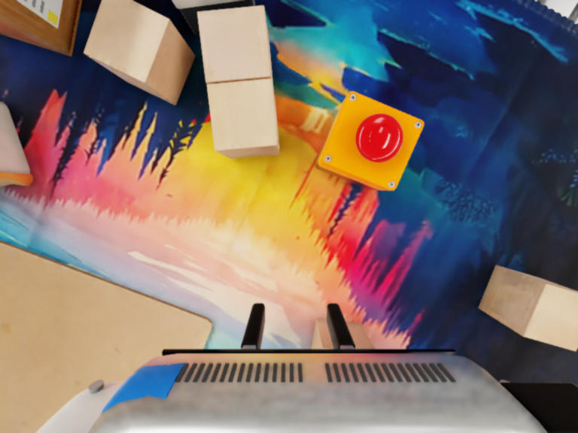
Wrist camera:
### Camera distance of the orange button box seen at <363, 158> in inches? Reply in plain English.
I'd say 8.6 in.

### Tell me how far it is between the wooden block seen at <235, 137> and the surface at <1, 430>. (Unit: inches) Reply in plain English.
My estimate is 19.3 in.

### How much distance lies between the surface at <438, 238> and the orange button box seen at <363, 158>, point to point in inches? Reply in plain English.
Around 6.1 in.

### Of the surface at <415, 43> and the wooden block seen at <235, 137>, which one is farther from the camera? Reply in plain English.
The surface at <415, 43> is further away.

